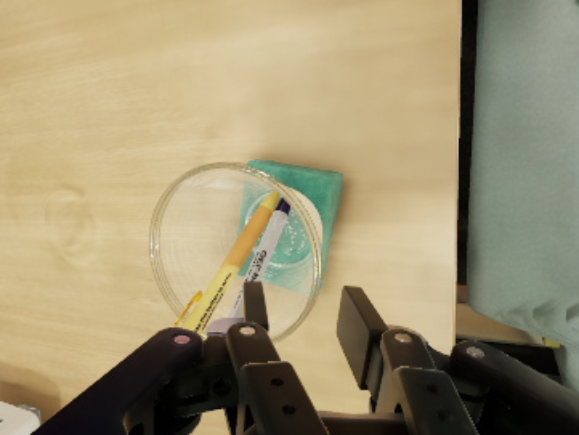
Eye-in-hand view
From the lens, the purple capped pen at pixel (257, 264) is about 24.4 cm away.
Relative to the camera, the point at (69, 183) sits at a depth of 37.2 cm.
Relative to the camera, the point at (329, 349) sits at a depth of 31.1 cm.
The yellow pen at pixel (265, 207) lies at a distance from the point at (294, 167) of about 3.7 cm.
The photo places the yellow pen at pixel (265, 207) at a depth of 26.6 cm.
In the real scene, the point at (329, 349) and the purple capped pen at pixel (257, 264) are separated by 10.6 cm, point to point.
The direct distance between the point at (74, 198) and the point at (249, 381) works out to 33.6 cm.
